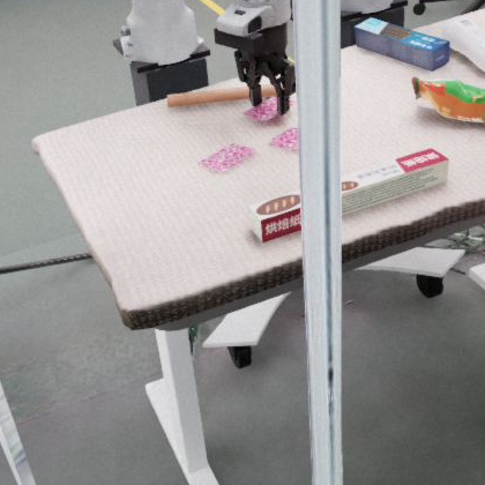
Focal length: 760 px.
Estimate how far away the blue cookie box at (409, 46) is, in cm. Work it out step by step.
Physical size ~ 20.9 cm
Edges: (354, 30), (449, 58)
Size in the image = sqrt((449 - 354)**2 + (58 - 30)**2) = 99 px
Distance = focal length * physical size / size in the image = 760 * 20.9 / 99 = 160.4 cm
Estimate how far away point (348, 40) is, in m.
1.788
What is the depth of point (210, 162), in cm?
127.7
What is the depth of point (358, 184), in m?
1.093
